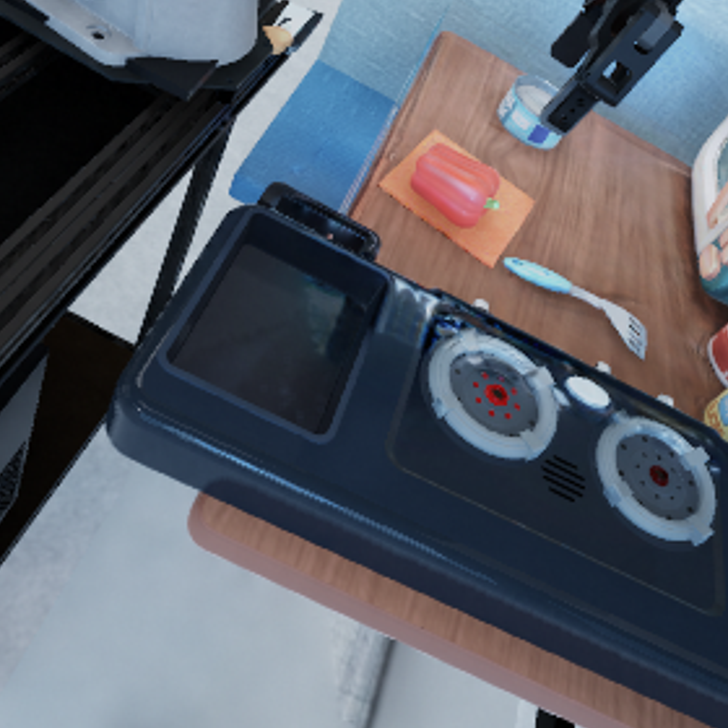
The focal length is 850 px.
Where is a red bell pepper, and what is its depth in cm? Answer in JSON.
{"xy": [451, 180], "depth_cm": 62.7}
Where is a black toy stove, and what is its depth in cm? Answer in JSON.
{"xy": [412, 482], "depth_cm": 43.5}
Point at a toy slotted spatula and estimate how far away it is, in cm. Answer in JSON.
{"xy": [565, 284], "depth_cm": 64.1}
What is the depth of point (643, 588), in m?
0.453
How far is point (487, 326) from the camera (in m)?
0.534
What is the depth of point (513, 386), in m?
0.509
